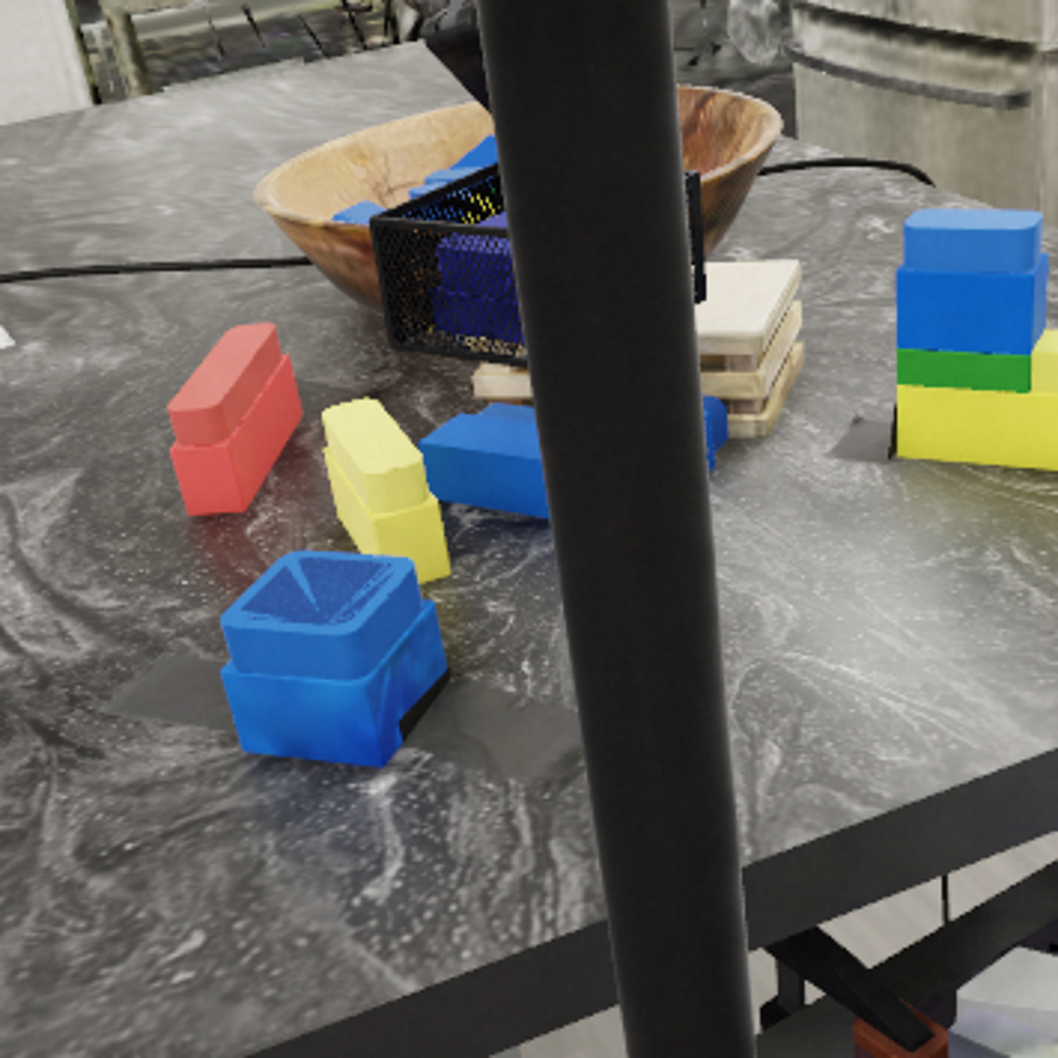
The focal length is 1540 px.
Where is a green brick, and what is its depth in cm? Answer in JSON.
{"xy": [970, 365], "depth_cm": 72.2}
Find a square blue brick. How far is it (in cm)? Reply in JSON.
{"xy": [362, 618], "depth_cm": 56.7}
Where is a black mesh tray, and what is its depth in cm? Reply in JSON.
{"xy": [391, 222], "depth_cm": 65.7}
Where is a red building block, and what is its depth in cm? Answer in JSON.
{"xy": [248, 415], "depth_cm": 81.6}
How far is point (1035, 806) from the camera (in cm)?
55.7
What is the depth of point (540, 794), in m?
0.56
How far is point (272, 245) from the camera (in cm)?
123.0
